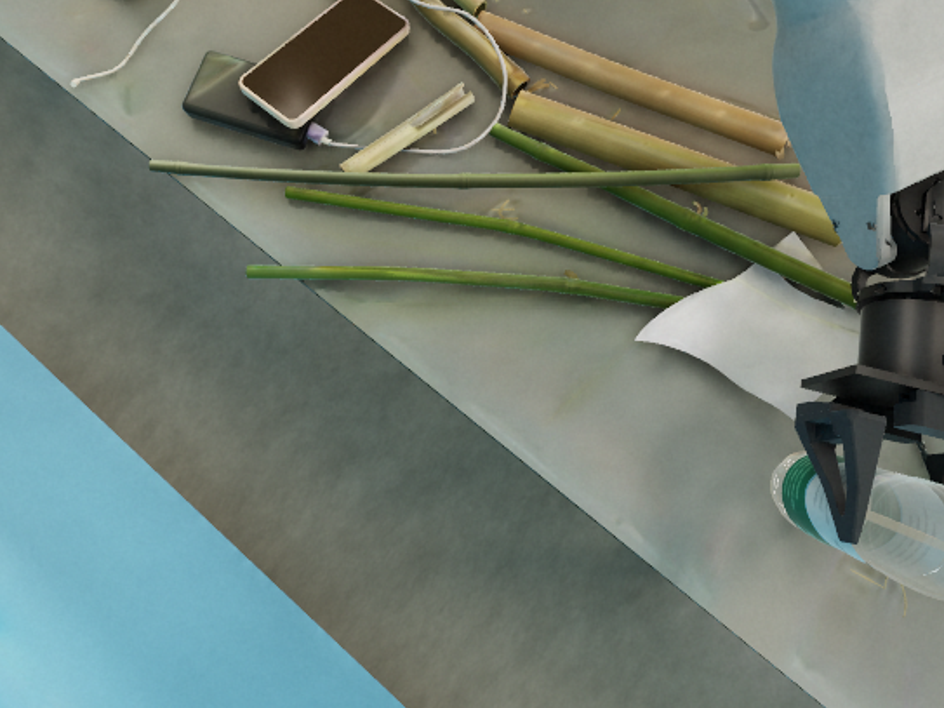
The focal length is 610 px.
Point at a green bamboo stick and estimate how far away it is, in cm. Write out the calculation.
Pixel: (458, 218)
Opposite edges: (292, 186), (705, 275)
Size in the image = √((705 - 292)² + (275 - 186)²) = 422 px
Real size ≈ 39.4 cm
Distance = focal length × real size / size in the image = 610 × 39.4 / 422 = 57.0 cm
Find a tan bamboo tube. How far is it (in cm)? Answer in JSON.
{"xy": [722, 115], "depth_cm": 58.7}
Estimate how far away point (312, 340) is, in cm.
139.0
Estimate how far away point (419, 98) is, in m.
0.621
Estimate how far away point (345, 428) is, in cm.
134.0
